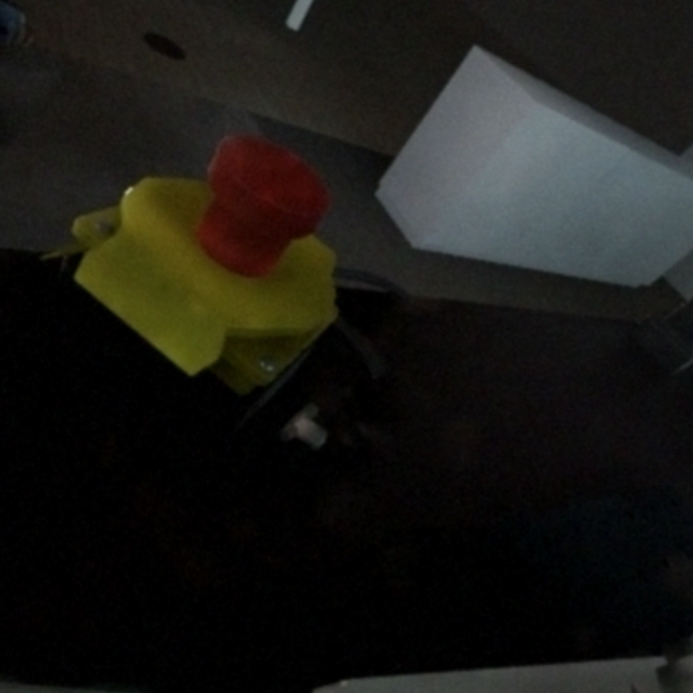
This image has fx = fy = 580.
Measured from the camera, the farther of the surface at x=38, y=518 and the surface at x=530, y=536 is the surface at x=530, y=536.
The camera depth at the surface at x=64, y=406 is 0.19m.
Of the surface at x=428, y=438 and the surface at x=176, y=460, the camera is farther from the surface at x=428, y=438.
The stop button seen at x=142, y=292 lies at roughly 0.17m from the camera.
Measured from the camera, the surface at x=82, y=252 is 0.20m away.
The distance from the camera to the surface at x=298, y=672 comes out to 0.16m.
